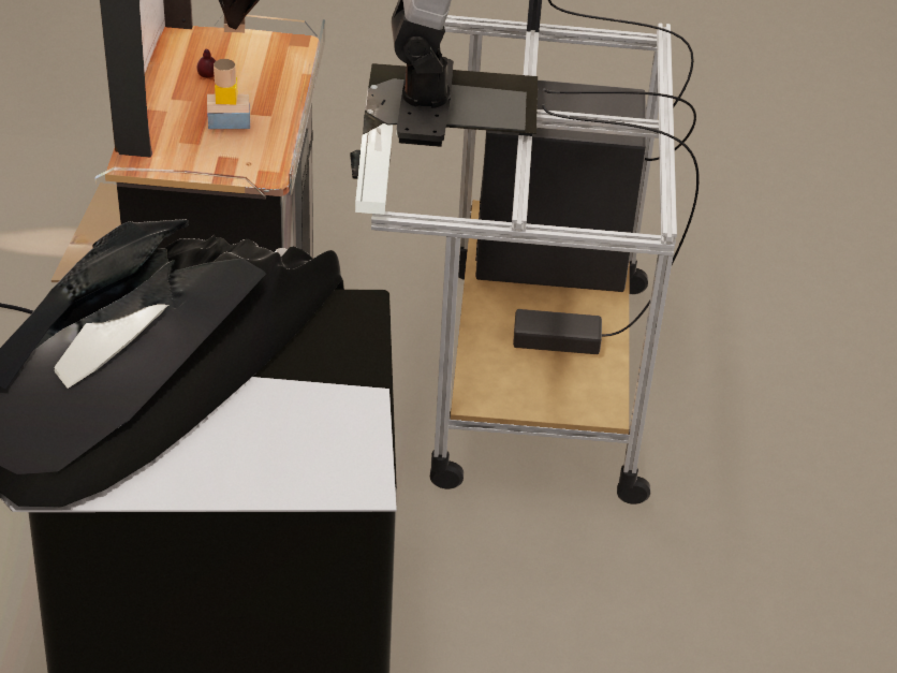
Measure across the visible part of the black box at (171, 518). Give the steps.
True span ≈ 43.7 cm
Edges: (30, 522), (395, 514)
Span in pixels = √((395 − 30)² + (522 − 514)²) = 365 px
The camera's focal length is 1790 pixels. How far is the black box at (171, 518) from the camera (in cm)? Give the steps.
Depth = focal length × true span / span in pixels = 1790 × 43.7 / 365 = 214.3 cm
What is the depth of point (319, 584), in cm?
226.8
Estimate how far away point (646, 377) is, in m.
2.690
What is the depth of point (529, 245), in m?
2.922
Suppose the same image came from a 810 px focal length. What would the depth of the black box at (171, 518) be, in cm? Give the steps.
Depth = focal length × true span / span in pixels = 810 × 43.7 / 365 = 97.0 cm
